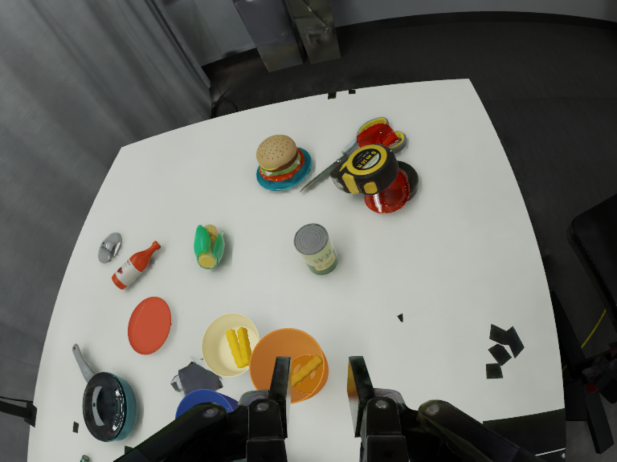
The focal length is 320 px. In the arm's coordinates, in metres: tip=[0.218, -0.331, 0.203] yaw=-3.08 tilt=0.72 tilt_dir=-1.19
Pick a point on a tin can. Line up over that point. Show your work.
Tin can: pixel (310, 237)
Where the gripper would land: (364, 391)
Error right in the image ≈ -0.046 m
Error up in the image ≈ 0.179 m
Image right, in the arm's axes = (cos(yaw), sin(yaw)) = (cos(-3.08), sin(-3.08)) = (-0.998, -0.062)
Image up, in the arm's axes = (-sin(yaw), cos(yaw)) = (0.062, -0.998)
Move = error right * image right + error up * image up = -0.046 * (-0.998, -0.062) + 0.179 * (0.062, -0.998) = (0.057, -0.176) m
New position = tip + move = (0.218, -0.331) + (0.057, -0.176) = (0.275, -0.507) m
Length of the move = sqrt(0.057^2 + (-0.176)^2) = 0.185 m
Lined up already (within 0.02 m)? 0.185 >= 0.02, so no
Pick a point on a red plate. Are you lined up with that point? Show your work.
Red plate: pixel (142, 323)
Where the gripper would land: (364, 391)
Error right in the image ≈ -0.342 m
Error up in the image ≈ 0.093 m
Image right, in the arm's axes = (cos(yaw), sin(yaw)) = (cos(-3.08), sin(-3.08)) = (-0.998, -0.062)
Image up, in the arm's axes = (-sin(yaw), cos(yaw)) = (0.062, -0.998)
Move = error right * image right + error up * image up = -0.342 * (-0.998, -0.062) + 0.093 * (0.062, -0.998) = (0.347, -0.072) m
New position = tip + move = (0.218, -0.331) + (0.347, -0.072) = (0.565, -0.403) m
Length of the move = sqrt(0.347^2 + (-0.072)^2) = 0.354 m
Lined up (within 0.02 m)? 0.354 >= 0.02, so no
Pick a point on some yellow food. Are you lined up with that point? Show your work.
Yellow food: pixel (244, 338)
Where the gripper would land: (364, 391)
Error right in the image ≈ -0.143 m
Error up in the image ≈ 0.068 m
Image right, in the arm's axes = (cos(yaw), sin(yaw)) = (cos(-3.08), sin(-3.08)) = (-0.998, -0.062)
Image up, in the arm's axes = (-sin(yaw), cos(yaw)) = (0.062, -0.998)
Move = error right * image right + error up * image up = -0.143 * (-0.998, -0.062) + 0.068 * (0.062, -0.998) = (0.147, -0.059) m
New position = tip + move = (0.218, -0.331) + (0.147, -0.059) = (0.365, -0.390) m
Length of the move = sqrt(0.147^2 + (-0.059)^2) = 0.158 m
Lined up (within 0.02 m)? 0.158 >= 0.02, so no
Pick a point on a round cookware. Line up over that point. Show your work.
Round cookware: pixel (100, 420)
Where the gripper would land: (364, 391)
Error right in the image ≈ -0.371 m
Error up in the image ≈ -0.075 m
Image right, in the arm's axes = (cos(yaw), sin(yaw)) = (cos(-3.08), sin(-3.08)) = (-0.998, -0.062)
Image up, in the arm's axes = (-sin(yaw), cos(yaw)) = (0.062, -0.998)
Move = error right * image right + error up * image up = -0.371 * (-0.998, -0.062) + (-0.075) * (0.062, -0.998) = (0.366, 0.098) m
New position = tip + move = (0.218, -0.331) + (0.366, 0.098) = (0.584, -0.233) m
Length of the move = sqrt(0.366^2 + 0.098^2) = 0.379 m
Lined up already (within 0.02 m)? 0.379 >= 0.02, so no
